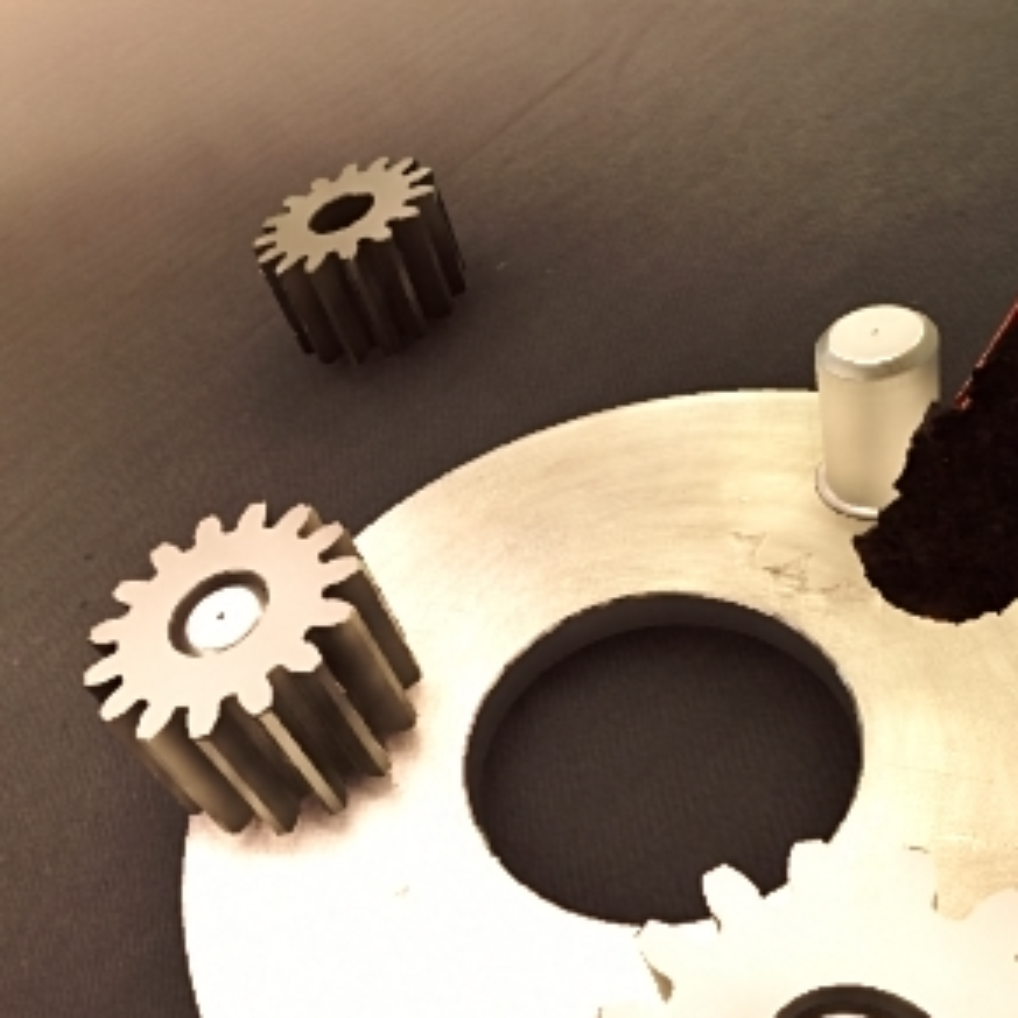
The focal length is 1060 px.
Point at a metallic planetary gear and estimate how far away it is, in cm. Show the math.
Location: (383, 278)
Edge pixels: (276, 301), (450, 224)
Apparent size = sqrt((450 - 276)^2 + (301 - 224)^2) = 190 px
True size ≈ 4.1 cm
Depth = focal length * true size / apparent size = 1060 * 4.1 / 190 = 22.9 cm
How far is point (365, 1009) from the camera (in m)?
0.130
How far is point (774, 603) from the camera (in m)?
0.146
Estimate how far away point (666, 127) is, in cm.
25.3
